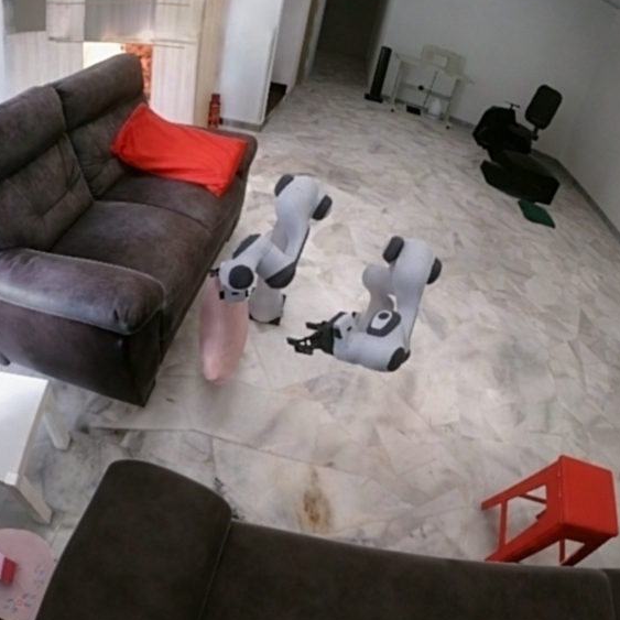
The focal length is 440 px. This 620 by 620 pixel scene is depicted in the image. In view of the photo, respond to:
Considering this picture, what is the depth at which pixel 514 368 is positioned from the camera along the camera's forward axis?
6.921 feet

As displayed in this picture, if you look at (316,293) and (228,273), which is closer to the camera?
(228,273)

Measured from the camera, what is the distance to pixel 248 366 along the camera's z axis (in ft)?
5.770

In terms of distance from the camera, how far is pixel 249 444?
149.7cm

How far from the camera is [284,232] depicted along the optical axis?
5.401 feet

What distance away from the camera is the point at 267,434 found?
1.544 metres

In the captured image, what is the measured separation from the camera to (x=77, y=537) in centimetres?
63.2

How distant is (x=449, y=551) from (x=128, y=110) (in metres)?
2.336

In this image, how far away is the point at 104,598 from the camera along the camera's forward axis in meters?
0.565

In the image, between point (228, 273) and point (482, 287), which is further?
point (482, 287)

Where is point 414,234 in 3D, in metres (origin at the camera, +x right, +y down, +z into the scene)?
(0.713, -0.516, 2.878)

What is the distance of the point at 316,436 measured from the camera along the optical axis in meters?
1.583

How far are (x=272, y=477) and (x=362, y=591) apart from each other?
26.74 inches

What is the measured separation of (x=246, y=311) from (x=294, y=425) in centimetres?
46.7

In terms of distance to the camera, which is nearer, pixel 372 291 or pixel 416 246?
pixel 416 246

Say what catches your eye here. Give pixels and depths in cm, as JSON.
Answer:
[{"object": "dark brown sofa", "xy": [115, 301], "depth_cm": 107.1}, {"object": "white side table", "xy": [12, 426], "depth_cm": 95.8}, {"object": "red pillow", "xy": [165, 145], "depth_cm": 182.0}, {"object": "red stool", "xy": [583, 503], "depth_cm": 104.1}]

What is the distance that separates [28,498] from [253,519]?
0.710 metres

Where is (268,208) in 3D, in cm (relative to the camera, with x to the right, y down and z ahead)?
(-26.1, -64.5, 270.9)
